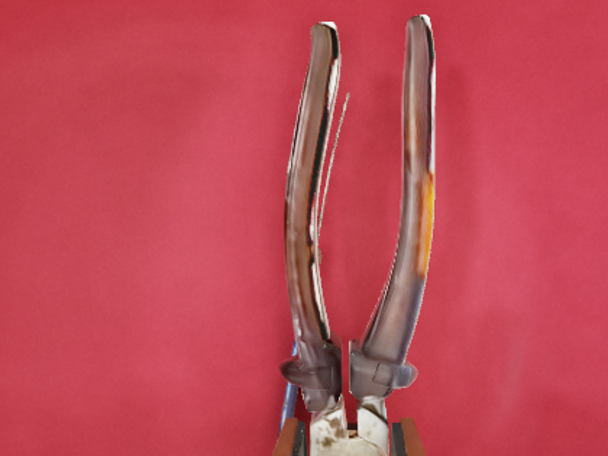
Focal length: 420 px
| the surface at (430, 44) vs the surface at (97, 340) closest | the surface at (430, 44) |
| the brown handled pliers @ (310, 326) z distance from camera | 132 millimetres |
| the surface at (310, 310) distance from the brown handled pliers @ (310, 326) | 5 millimetres |
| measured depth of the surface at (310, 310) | 132 millimetres |
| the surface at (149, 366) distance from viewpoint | 157 millimetres |
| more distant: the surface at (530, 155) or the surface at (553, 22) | the surface at (530, 155) |
